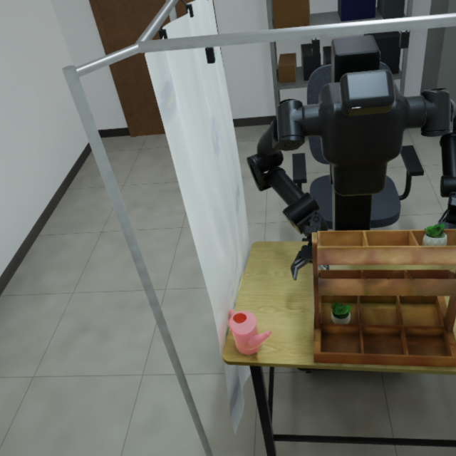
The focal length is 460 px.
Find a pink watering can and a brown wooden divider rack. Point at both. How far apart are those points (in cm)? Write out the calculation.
Pink watering can: at (246, 338), depth: about 147.3 cm
Brown wooden divider rack: at (418, 311), depth: about 158.4 cm
Difference across the image: about 58.9 cm
Depth difference = 158.4 - 147.3 = 11.1 cm
Total distance = sqrt(difference across the image^2 + depth difference^2) = sqrt(58.9^2 + 11.1^2) = 59.9 cm
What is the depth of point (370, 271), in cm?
145.4
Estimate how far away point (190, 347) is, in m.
2.497
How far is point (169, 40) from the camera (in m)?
0.825
